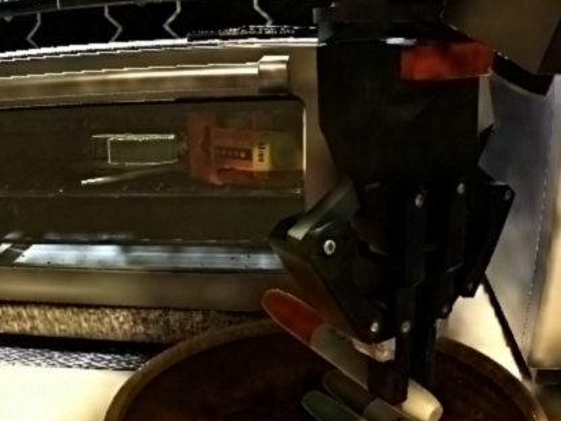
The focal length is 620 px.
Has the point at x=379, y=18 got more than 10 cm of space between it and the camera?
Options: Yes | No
Yes
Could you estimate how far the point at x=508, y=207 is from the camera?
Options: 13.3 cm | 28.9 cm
28.9 cm
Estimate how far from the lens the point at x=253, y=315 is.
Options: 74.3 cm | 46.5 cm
46.5 cm
